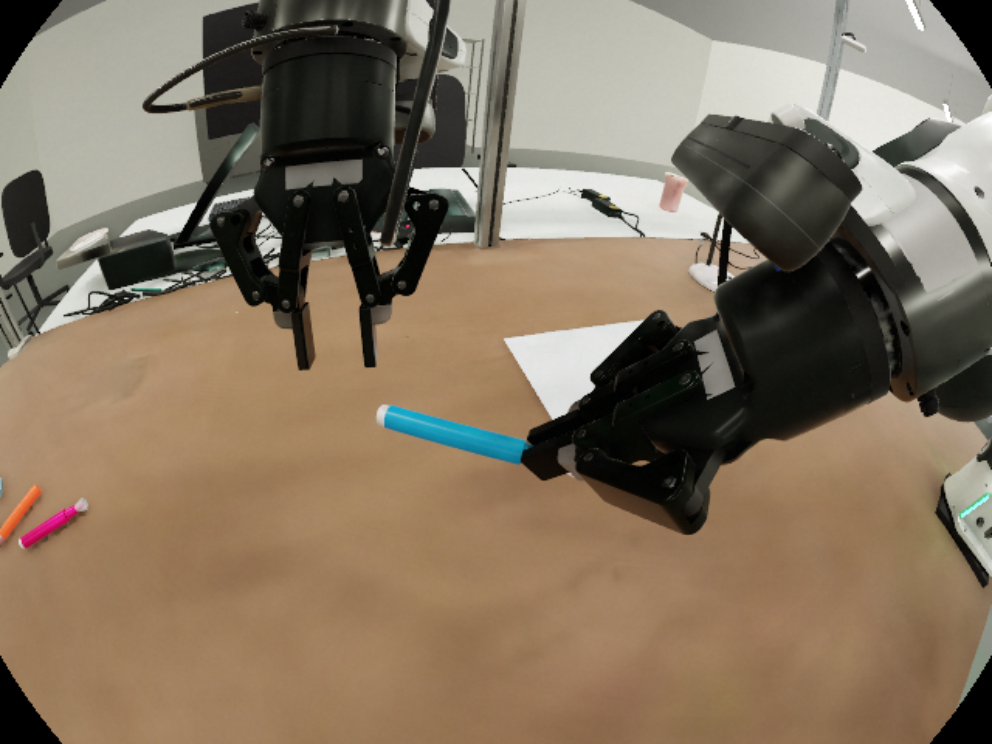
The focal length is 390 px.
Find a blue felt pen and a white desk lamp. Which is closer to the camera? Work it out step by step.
Blue felt pen: at (458, 431), depth ~ 22.4 cm
White desk lamp: at (704, 272), depth ~ 78.3 cm
Compare the depths: 22.4 < 78.3
Answer: blue felt pen
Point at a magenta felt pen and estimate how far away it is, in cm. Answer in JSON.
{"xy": [82, 504], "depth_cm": 24.3}
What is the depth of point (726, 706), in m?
0.20
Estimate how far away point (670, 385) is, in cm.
15.4
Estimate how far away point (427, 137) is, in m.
0.25
